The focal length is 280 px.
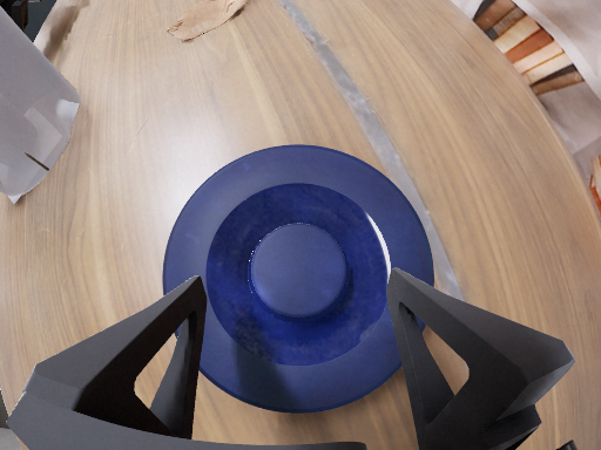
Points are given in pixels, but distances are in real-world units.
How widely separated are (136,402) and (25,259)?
280 millimetres

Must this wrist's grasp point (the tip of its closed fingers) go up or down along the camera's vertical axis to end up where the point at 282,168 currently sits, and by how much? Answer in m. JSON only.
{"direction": "up", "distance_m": 0.057}

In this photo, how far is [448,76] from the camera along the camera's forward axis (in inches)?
9.92

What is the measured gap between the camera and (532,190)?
0.710 feet

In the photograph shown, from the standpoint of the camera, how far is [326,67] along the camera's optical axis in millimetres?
249

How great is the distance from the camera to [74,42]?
28.5 cm

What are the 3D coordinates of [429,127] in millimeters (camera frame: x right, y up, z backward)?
(117, 90, -231)

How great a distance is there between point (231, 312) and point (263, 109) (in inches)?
6.84

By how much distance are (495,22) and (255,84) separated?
1.162ft

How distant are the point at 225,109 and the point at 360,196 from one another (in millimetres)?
154

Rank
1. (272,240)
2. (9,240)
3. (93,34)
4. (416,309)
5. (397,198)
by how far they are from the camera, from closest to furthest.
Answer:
(416,309) → (272,240) → (397,198) → (9,240) → (93,34)

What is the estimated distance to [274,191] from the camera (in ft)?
0.510

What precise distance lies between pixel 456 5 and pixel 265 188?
44.6 centimetres

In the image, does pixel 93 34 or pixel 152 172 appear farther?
pixel 93 34

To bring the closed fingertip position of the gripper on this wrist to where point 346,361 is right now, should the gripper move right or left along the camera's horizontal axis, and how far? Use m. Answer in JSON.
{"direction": "right", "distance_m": 0.025}

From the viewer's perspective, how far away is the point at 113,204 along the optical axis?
209 millimetres

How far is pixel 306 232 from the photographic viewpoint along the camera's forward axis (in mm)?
136

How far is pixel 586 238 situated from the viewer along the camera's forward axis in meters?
0.203

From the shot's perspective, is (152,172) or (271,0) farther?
(271,0)

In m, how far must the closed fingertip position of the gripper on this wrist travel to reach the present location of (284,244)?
0.026

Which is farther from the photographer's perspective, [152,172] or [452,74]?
[452,74]

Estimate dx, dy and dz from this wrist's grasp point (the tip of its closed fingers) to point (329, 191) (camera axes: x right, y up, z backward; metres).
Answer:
(0.017, 0.043, -0.041)

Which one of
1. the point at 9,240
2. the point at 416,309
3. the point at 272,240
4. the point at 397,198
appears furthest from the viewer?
the point at 9,240

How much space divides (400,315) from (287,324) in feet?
0.204

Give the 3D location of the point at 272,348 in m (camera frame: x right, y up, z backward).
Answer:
(-0.014, -0.063, -0.135)

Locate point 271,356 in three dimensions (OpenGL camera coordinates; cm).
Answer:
(-1.4, -6.7, -13.2)

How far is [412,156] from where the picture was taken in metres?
0.222
